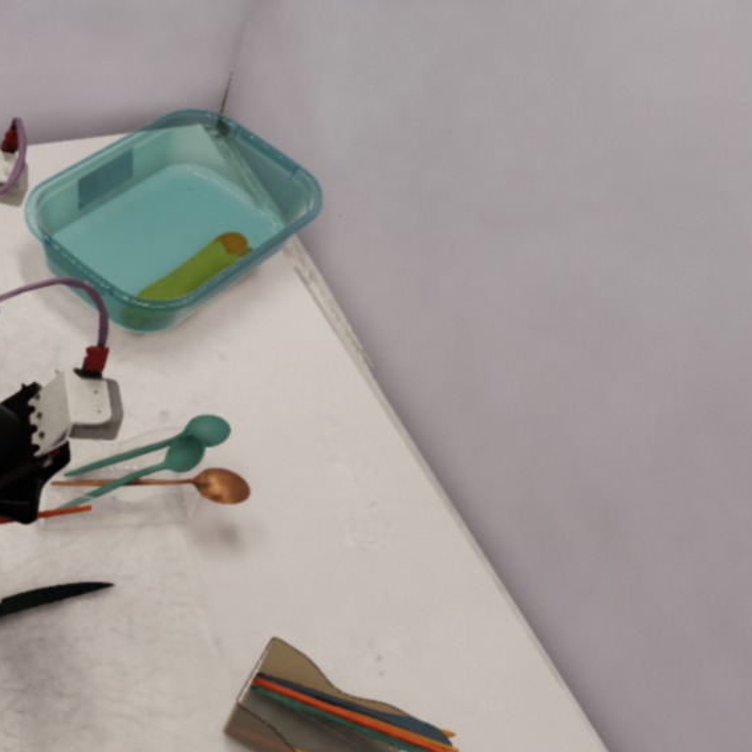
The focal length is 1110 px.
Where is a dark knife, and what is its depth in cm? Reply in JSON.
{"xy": [382, 716], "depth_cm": 100.4}
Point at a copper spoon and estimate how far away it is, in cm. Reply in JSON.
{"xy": [228, 487], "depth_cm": 111.2}
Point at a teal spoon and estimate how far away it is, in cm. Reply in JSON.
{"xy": [188, 452], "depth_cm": 114.5}
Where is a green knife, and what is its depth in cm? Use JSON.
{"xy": [382, 738], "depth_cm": 99.2}
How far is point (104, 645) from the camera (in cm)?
105.8
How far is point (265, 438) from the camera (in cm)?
126.1
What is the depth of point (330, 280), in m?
1.462
